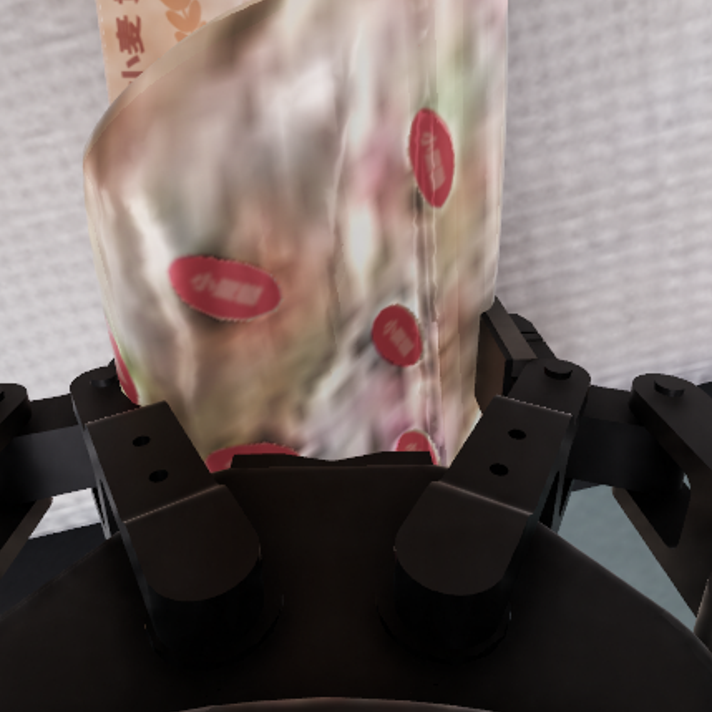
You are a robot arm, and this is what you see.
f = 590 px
Is the spot at 603,19 nearer to the camera than the spot at 123,521, or the other way round?
A: the spot at 123,521
B: the spot at 603,19
A

How far is the spot at 236,382 from where the picture was taken?
A: 104 millimetres
B: 54 millimetres
C: 202 millimetres
A

For this image, is the camera closer to the spot at 619,601 or not, when compared with the spot at 292,420?
A: Yes
B: No
A

I need the actual distance from the spot at 123,521 to the spot at 292,420, not the on-screen one.
A: 46 millimetres
B: 435 millimetres
C: 97 millimetres
D: 205 millimetres
A

the depth at the spot at 208,342?
A: 98 millimetres
B: 46 millimetres
A

